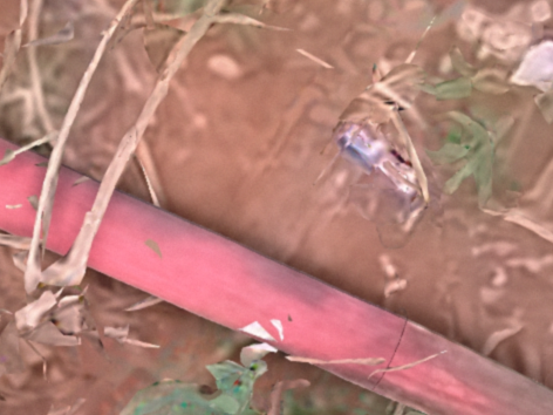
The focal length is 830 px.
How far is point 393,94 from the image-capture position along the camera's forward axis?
1.292ft

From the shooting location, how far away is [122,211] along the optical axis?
1.317 ft

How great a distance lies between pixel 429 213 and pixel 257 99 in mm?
104

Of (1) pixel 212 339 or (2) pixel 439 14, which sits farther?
(1) pixel 212 339

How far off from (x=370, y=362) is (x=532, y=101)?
15.1cm

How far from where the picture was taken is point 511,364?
442 mm

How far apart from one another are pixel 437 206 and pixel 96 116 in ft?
0.570

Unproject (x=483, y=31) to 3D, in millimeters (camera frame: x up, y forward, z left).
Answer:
(84, 394, -98)

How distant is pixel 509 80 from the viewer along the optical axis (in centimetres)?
40.0

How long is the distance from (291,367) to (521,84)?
0.606ft

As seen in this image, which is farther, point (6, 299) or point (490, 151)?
point (6, 299)

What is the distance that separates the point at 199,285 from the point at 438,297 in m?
0.125

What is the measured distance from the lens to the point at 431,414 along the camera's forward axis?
42.0 centimetres

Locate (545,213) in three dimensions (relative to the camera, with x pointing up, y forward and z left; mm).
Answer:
(-3, 421, -137)

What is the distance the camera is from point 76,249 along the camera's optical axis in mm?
393

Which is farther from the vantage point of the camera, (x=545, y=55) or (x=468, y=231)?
(x=468, y=231)

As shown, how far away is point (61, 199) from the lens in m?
0.399

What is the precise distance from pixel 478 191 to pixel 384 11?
0.323 ft

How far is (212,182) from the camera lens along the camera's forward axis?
1.365 ft

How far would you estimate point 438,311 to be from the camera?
0.434m

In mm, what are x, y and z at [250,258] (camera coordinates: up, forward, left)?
(-25, 406, 13)
